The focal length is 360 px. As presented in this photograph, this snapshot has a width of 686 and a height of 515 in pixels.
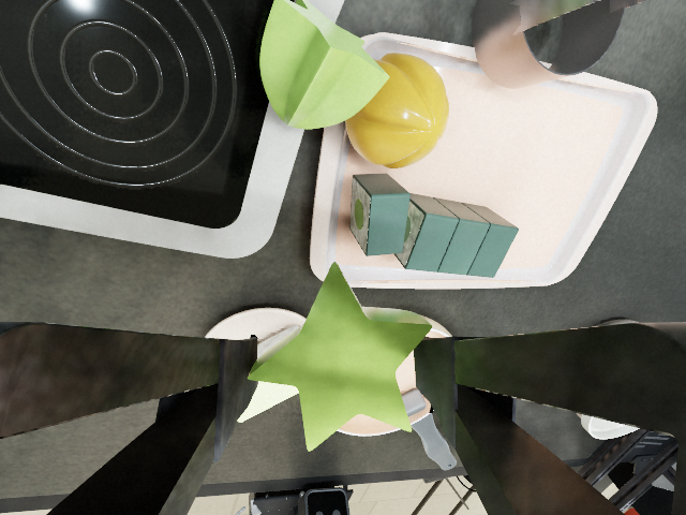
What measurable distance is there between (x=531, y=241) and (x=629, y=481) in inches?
24.89

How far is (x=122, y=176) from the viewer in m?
0.153

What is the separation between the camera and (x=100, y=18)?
0.414 feet

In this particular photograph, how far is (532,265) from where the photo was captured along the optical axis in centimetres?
28.8

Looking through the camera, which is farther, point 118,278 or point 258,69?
point 118,278

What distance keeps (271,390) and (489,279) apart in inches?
7.03

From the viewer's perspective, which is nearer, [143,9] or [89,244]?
[143,9]

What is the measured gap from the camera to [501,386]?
6.0 centimetres

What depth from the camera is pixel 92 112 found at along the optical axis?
0.139 metres

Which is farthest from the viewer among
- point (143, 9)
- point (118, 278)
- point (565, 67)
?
point (118, 278)

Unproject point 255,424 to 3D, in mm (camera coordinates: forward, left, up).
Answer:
(306, 74, -142)

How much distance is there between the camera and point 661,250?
32.4cm

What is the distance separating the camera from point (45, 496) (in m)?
0.291

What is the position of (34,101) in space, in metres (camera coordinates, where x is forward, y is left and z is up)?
(0.133, 0.114, 0.058)

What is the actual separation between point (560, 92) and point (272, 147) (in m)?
0.180

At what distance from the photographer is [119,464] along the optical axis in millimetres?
64

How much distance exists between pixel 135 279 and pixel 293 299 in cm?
9.7
